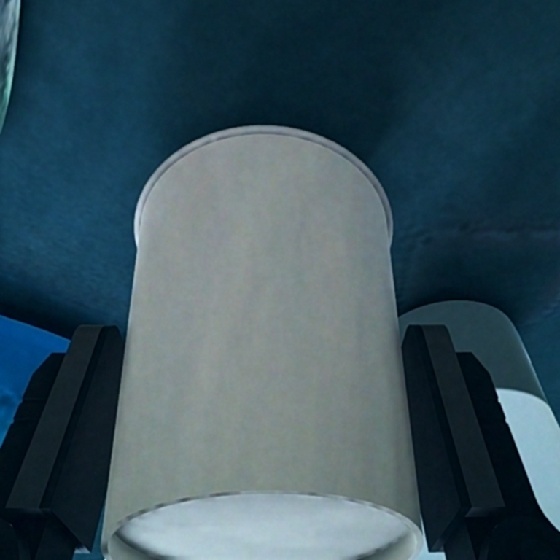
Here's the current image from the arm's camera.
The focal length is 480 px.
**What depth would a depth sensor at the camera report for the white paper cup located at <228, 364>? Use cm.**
The white paper cup located at <228, 364> lies at roughly 7.4 cm from the camera.

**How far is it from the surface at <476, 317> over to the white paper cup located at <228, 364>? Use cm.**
Between the surface at <476, 317> and the white paper cup located at <228, 364>, the distance is 15.3 cm.

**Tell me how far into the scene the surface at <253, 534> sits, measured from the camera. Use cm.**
Along the camera's viewing axis, the surface at <253, 534> is 8.5 cm out.

